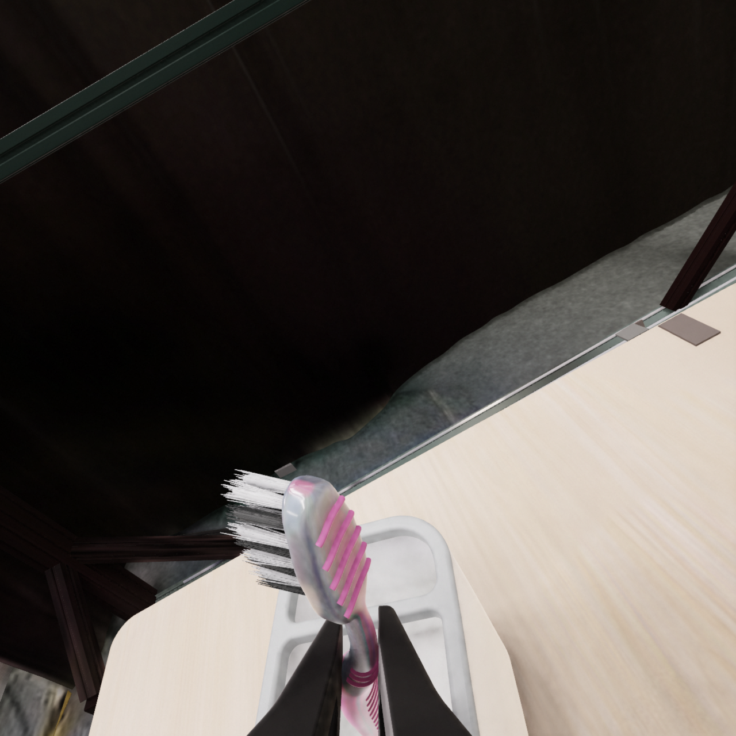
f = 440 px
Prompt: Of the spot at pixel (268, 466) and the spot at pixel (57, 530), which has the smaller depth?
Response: The spot at pixel (57, 530)

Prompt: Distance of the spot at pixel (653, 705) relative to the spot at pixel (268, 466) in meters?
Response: 1.279 m

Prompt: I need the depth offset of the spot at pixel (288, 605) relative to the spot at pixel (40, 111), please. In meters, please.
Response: -0.645 m

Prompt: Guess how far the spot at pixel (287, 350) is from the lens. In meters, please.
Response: 1.174 m

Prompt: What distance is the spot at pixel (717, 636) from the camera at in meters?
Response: 0.203 m

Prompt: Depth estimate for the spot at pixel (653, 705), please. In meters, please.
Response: 0.195 m

